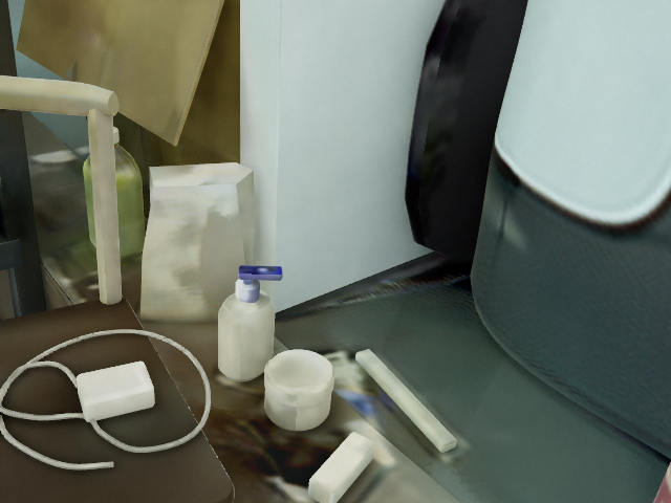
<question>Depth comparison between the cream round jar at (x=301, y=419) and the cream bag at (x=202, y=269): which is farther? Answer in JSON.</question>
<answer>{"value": "cream bag"}</answer>
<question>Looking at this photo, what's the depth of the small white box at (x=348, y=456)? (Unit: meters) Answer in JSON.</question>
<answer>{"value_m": 0.815}</answer>
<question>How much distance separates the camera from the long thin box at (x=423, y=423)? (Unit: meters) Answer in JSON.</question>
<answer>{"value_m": 0.890}</answer>
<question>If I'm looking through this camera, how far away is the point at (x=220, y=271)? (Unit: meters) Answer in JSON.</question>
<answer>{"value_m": 1.013}</answer>
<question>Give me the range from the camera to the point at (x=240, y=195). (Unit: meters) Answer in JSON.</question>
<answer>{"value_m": 0.970}</answer>
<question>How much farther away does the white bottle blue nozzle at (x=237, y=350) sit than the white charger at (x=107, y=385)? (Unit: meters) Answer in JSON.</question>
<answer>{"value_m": 0.193}</answer>
